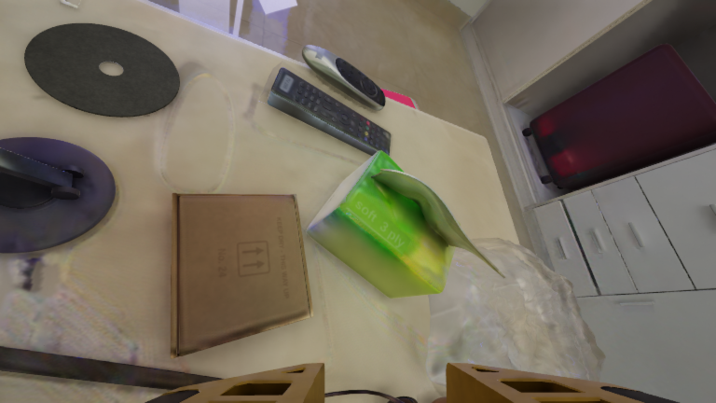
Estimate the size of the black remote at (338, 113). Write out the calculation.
Actual size: about 17.6 cm
Edges: (267, 79), (392, 140)
Apparent size = sqrt((392 - 267)^2 + (140 - 79)^2) = 139 px
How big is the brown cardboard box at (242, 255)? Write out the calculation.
Actual size: about 10.7 cm
Edges: (241, 338), (243, 194)
Apparent size = sqrt((243 - 241)^2 + (338 - 194)^2) = 144 px
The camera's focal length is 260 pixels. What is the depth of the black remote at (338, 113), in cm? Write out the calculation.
Depth = focal length * actual size / apparent size = 260 * 17.6 / 139 = 32.9 cm
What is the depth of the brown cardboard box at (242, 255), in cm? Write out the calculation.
Depth = focal length * actual size / apparent size = 260 * 10.7 / 144 = 19.3 cm
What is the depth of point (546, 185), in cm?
156.4
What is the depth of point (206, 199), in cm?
19.7
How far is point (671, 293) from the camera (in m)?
0.945
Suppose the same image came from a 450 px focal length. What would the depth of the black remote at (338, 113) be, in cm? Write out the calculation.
Depth = focal length * actual size / apparent size = 450 * 17.6 / 139 = 57.0 cm
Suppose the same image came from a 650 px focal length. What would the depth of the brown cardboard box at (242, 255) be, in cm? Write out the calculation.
Depth = focal length * actual size / apparent size = 650 * 10.7 / 144 = 48.3 cm
